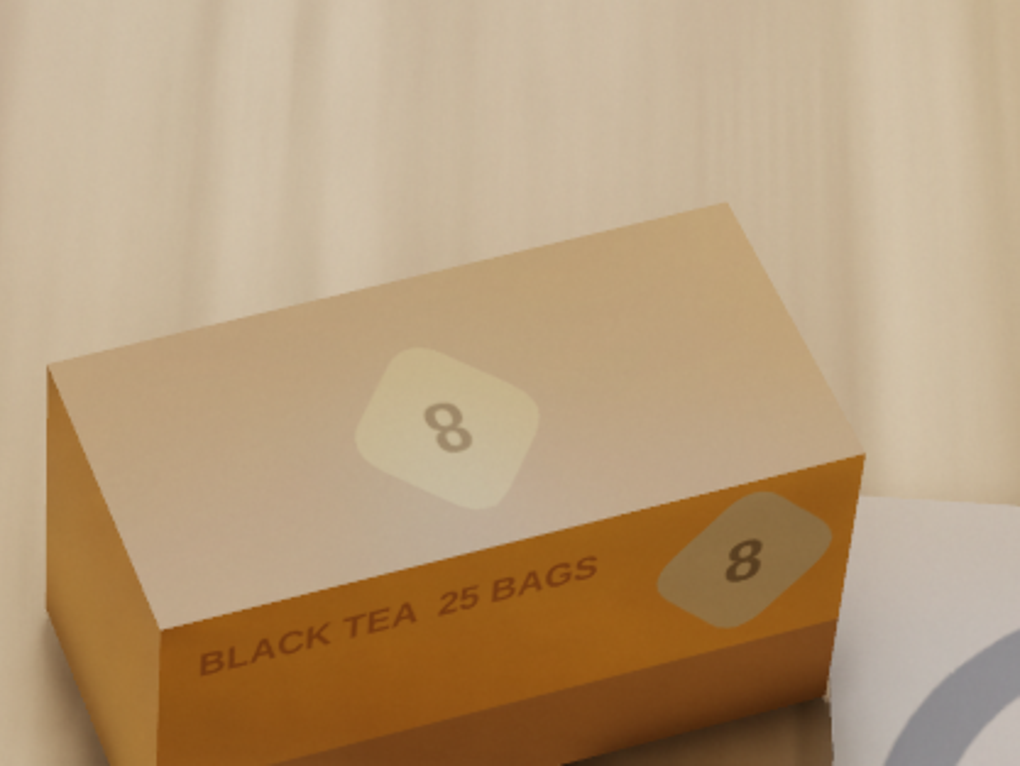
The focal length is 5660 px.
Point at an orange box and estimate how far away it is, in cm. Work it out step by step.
Location: (284, 466)
Opposite edges: (51, 624), (853, 433)
Size in pixels = √((853 - 51)² + (624 - 433)²) = 824 px
Physical size ≈ 17.0 cm
Depth = focal length × physical size / size in pixels = 5660 × 17.0 / 824 = 116.8 cm
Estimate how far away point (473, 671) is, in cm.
113.9
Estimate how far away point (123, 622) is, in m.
1.127
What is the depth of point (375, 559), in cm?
110.9
